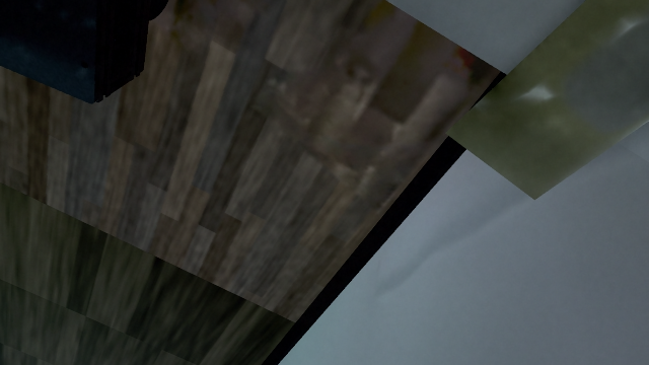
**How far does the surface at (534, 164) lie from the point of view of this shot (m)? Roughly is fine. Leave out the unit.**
0.13

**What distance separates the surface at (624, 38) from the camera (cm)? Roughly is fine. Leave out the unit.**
10

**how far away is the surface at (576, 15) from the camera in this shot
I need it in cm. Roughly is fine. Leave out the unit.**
10

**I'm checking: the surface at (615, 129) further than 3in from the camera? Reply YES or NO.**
YES

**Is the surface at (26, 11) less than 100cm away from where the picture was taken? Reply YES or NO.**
YES

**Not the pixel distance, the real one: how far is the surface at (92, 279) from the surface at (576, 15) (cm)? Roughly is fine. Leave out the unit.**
182

